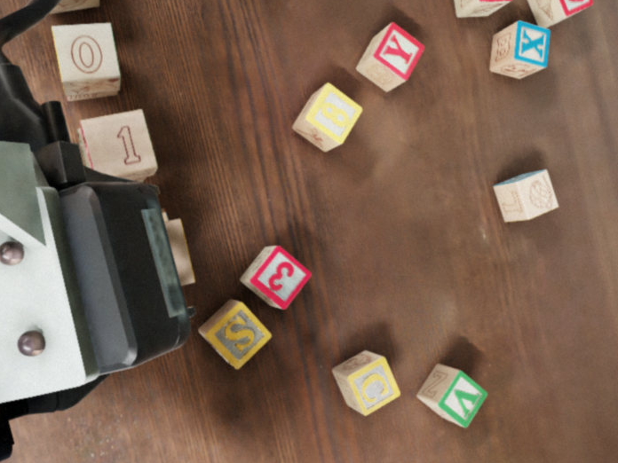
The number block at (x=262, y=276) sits 37.8 cm from the camera.
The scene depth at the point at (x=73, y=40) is 32.0 cm.
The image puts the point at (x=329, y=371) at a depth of 42.0 cm.
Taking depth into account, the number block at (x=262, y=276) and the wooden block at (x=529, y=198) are 20.7 cm apart.
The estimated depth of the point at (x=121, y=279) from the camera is 12.9 cm.
